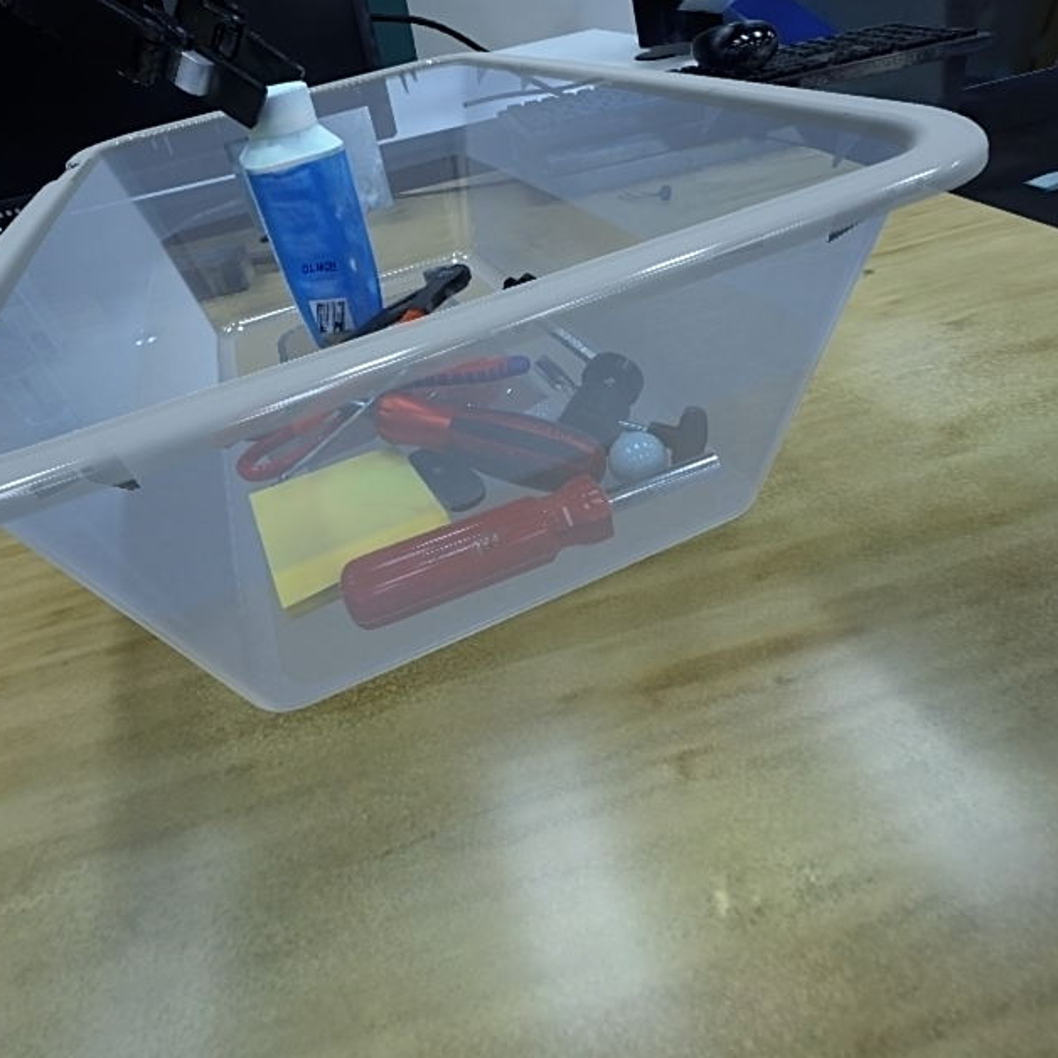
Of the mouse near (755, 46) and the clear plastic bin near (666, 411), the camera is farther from the mouse.
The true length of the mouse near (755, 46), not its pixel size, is 86 mm.
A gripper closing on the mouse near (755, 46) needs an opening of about 43 mm.
